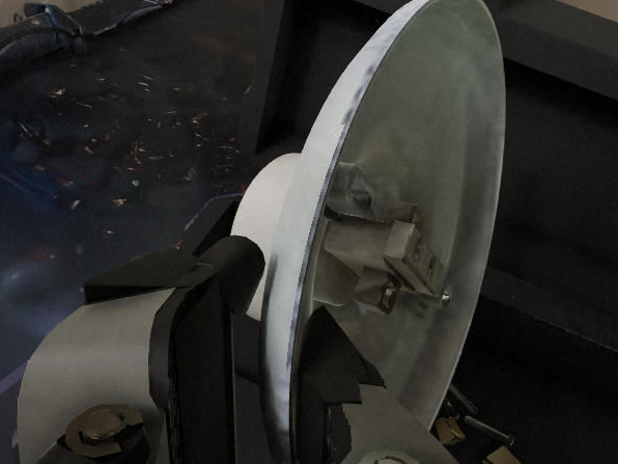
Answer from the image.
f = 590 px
Input: What is the distance between the brass-coloured block at (502, 458) and the spot at pixel (279, 181), measured point to point? Reply in plain English.
Output: Roughly 18 cm.
Input: Along the viewing direction, how far away is the brass-coloured block at (502, 458)? Reply in plain English.
Output: Looks like 26 cm.
Input: Which is closer to the camera if you compare the spot at pixel (470, 235) and the spot at pixel (105, 385)? Reply in plain English.
Output: That would be the spot at pixel (105, 385).
